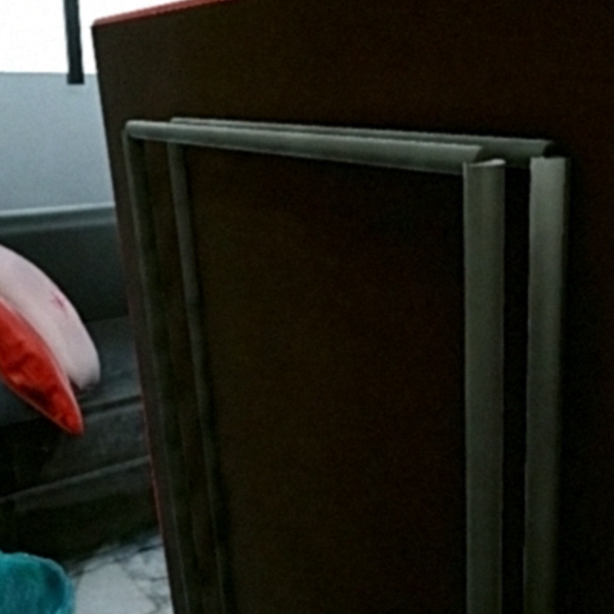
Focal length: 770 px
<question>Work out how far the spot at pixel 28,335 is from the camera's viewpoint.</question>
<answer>150.4 centimetres.</answer>
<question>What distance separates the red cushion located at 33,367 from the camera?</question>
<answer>146.7 centimetres.</answer>
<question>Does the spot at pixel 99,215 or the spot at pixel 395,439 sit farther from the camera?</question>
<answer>The spot at pixel 99,215.</answer>
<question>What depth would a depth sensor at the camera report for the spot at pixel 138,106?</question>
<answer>85.2 centimetres.</answer>
